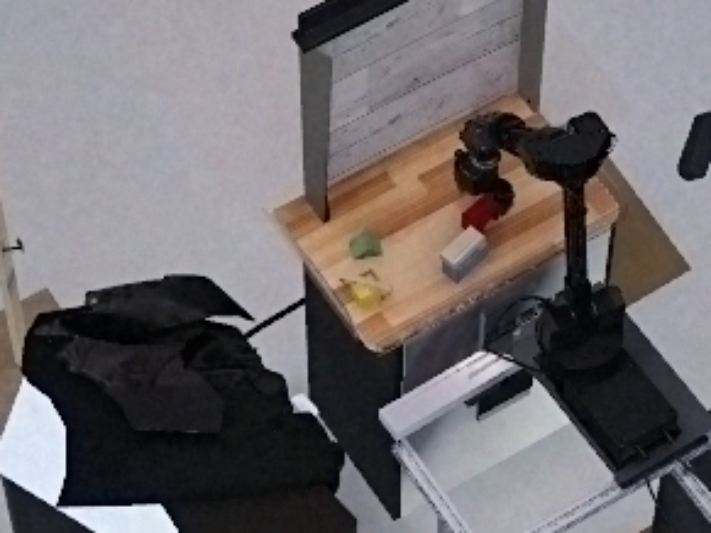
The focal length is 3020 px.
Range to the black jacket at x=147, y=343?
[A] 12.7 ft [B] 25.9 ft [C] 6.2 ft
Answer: [A]
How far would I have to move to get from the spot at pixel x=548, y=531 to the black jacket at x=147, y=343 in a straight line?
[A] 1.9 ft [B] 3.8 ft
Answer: [A]
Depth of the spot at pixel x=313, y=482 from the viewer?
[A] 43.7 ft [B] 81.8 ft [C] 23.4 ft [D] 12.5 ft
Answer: [D]
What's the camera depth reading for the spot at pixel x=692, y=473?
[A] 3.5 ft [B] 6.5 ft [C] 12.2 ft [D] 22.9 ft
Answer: [C]
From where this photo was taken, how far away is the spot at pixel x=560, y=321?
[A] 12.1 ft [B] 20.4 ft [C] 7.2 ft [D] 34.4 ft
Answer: [A]
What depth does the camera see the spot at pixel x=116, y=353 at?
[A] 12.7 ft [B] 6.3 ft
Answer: [A]
